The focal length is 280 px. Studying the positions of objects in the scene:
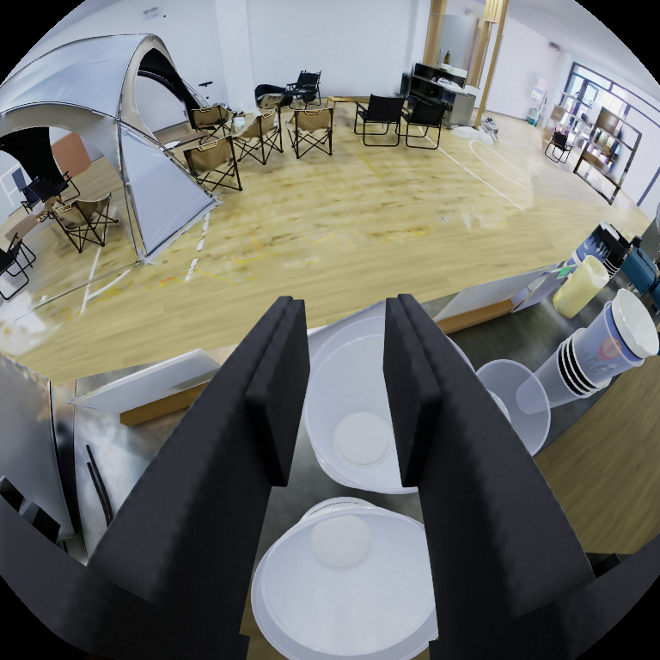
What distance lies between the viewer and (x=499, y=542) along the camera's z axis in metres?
0.02

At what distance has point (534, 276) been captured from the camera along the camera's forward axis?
15.17 inches

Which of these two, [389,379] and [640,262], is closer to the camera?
[389,379]

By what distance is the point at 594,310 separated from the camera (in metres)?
0.52

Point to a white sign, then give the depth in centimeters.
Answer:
(134, 398), 33.0 centimeters

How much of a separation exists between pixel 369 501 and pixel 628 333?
1.264 feet

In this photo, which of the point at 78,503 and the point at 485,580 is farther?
the point at 78,503

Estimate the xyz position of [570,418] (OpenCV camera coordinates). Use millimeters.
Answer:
(460, 169, 386)

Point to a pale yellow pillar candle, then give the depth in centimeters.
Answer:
(565,302), 48.2 centimeters

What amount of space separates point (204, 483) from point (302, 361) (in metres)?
0.04

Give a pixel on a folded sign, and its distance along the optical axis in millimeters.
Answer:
[550, 280], 406 millimeters

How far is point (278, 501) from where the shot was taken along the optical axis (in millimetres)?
337

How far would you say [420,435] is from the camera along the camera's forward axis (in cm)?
3.8

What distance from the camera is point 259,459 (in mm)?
41

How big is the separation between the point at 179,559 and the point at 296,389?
45 millimetres

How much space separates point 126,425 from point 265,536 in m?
0.29

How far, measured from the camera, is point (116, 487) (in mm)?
320

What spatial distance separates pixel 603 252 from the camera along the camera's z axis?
0.43 metres

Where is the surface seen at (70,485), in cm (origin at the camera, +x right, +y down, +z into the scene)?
(-47.4, 28.5, 30.2)

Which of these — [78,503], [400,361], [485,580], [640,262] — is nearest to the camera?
[485,580]
